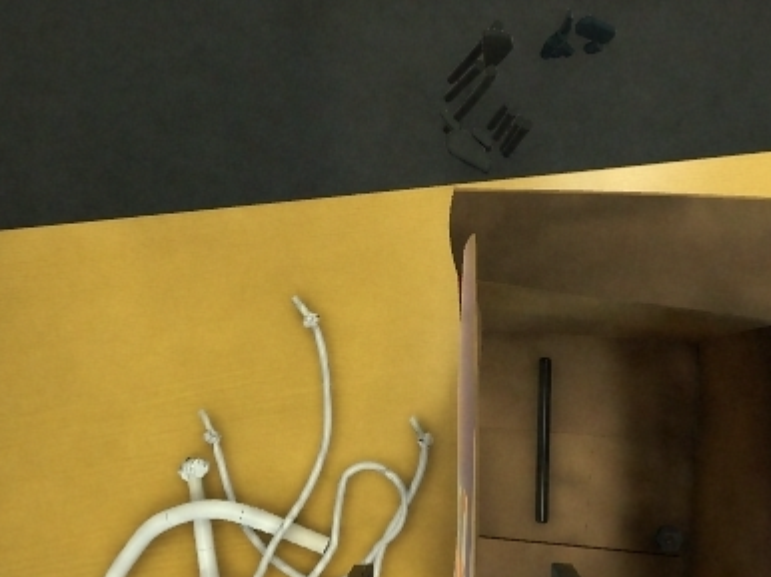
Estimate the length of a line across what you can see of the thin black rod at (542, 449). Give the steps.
True span: about 12.2 cm
Edges: (541, 522), (545, 357)
Span in the image = sqrt((545 - 541)^2 + (522 - 357)^2) = 165 px
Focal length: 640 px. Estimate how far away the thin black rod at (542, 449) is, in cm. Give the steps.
Depth = focal length * true span / span in the image = 640 * 12.2 / 165 = 47.3 cm
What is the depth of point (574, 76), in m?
1.529
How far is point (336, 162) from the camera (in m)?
1.558
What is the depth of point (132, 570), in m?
0.505
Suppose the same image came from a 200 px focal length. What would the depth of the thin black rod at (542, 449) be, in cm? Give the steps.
Depth = focal length * true span / span in the image = 200 * 12.2 / 165 = 14.8 cm
